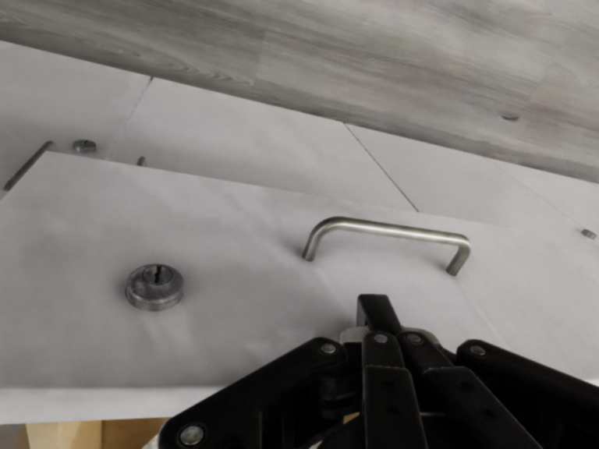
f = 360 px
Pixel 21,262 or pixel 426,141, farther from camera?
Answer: pixel 426,141
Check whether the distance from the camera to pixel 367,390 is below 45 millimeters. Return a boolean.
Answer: false
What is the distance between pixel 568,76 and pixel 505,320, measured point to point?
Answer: approx. 1109 millimeters
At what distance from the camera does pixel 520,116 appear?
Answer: approx. 1042 millimeters
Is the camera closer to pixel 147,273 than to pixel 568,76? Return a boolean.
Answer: true
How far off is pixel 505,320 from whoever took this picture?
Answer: approx. 210 millimeters
